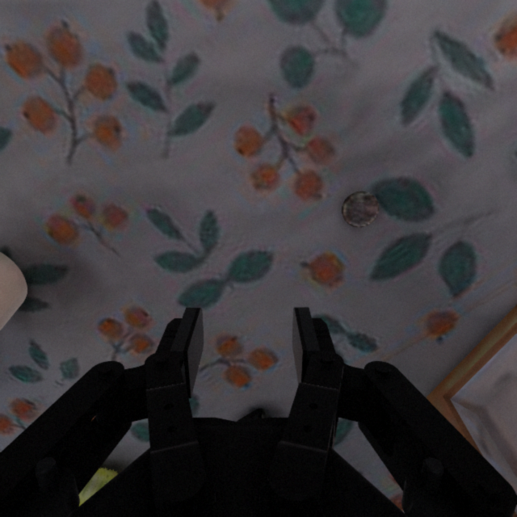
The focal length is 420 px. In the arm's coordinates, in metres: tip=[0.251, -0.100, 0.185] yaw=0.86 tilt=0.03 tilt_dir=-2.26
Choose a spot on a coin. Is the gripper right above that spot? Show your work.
Coin: pixel (356, 212)
Spot straight below the gripper: (255, 243)
Gap right in the picture ~ 0.069 m
Gap up in the picture ~ 0.024 m
Picture right, in the arm's axes = (cos(yaw), sin(yaw)) = (cos(0.86), sin(0.86)) = (0.652, 0.758)
Picture up, in the arm's axes = (-sin(yaw), cos(yaw)) = (-0.758, 0.652)
Move = gap right * picture right + gap up * picture up = 0.069 * (0.652, 0.758) + 0.024 * (-0.758, 0.652) = (0.027, 0.068) m
Goal = tip + move = (0.251, -0.100) + (0.027, 0.068) = (0.278, -0.032) m
Length of the move = sqrt(0.027**2 + 0.068**2) = 0.073 m
Lined up (within 0.02 m)? 0.073 >= 0.02, so no
